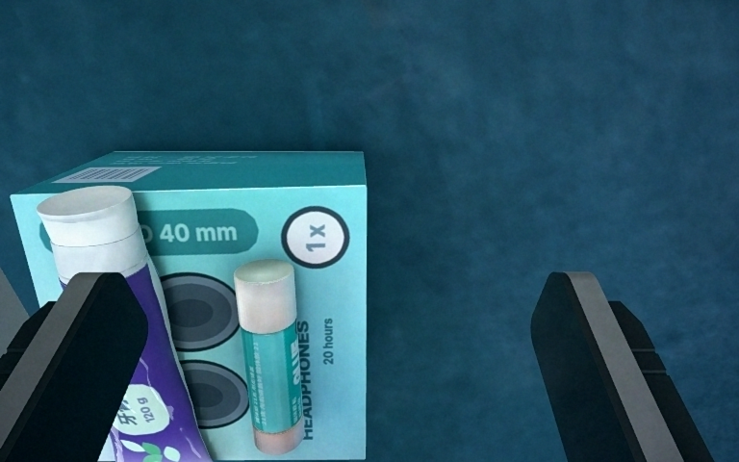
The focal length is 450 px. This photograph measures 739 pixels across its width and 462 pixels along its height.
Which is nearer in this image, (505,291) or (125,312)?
(125,312)

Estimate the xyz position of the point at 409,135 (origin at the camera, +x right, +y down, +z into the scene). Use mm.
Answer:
(26, -61, 290)

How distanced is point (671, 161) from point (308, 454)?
29.2 cm

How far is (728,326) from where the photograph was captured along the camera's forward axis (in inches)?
13.29

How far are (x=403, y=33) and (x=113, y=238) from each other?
19.5 centimetres

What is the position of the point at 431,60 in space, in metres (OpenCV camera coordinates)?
(0.038, -0.104, 0.275)

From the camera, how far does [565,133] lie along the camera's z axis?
0.951ft

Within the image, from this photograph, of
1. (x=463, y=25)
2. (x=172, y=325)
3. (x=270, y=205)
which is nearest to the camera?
(x=270, y=205)

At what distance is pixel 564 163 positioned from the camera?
0.296 metres

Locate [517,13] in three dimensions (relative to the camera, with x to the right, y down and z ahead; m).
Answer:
(0.087, -0.128, 0.267)

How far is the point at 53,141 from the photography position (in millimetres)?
290

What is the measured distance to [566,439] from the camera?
0.271 feet

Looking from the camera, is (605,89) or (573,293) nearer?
(573,293)

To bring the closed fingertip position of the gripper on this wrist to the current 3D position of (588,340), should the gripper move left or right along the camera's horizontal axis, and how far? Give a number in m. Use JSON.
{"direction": "right", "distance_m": 0.043}

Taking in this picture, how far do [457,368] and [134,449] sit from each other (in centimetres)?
22.2

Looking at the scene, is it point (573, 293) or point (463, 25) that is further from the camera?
point (463, 25)

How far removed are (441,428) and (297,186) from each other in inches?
10.32

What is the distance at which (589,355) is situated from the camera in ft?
0.242

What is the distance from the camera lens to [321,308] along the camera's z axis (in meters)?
0.221

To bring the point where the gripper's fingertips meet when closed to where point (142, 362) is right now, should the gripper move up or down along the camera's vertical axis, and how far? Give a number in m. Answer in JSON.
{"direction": "down", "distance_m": 0.047}

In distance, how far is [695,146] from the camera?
0.293 metres

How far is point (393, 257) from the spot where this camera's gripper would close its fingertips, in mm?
220

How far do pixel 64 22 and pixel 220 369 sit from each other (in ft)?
0.732

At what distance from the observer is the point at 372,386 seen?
13.93 inches

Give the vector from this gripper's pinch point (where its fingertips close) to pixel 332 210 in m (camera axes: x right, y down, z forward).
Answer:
(-0.010, -0.019, 0.104)

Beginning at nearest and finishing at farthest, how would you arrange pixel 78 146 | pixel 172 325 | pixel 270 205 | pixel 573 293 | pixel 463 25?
pixel 573 293, pixel 270 205, pixel 172 325, pixel 463 25, pixel 78 146
